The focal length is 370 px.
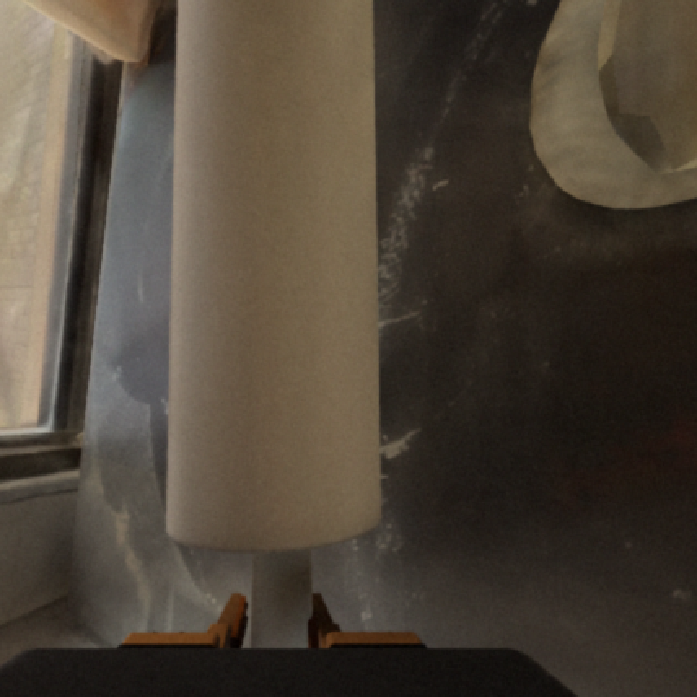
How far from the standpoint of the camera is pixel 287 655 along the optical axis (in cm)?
8.1

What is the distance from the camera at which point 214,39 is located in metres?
0.139

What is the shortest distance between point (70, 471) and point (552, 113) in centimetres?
45.3

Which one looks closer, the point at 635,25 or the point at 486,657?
the point at 486,657

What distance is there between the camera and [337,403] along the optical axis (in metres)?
0.133

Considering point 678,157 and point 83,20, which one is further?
point 83,20

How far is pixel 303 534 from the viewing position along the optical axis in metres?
0.117

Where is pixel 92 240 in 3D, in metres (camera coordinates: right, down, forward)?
(-0.295, -0.117, 0.374)

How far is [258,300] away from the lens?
124mm

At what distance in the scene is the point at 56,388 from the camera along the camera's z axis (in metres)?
0.333

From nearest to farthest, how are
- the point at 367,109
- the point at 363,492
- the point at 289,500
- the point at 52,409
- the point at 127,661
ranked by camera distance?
the point at 127,661, the point at 289,500, the point at 363,492, the point at 367,109, the point at 52,409

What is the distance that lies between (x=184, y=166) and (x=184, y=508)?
0.127 m

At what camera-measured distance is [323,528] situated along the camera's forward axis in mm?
122

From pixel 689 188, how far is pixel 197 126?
0.181 metres

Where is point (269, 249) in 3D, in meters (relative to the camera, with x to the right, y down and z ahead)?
(-0.031, -0.032, 0.128)

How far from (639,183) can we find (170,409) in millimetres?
197

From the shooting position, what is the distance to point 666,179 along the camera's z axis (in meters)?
0.167
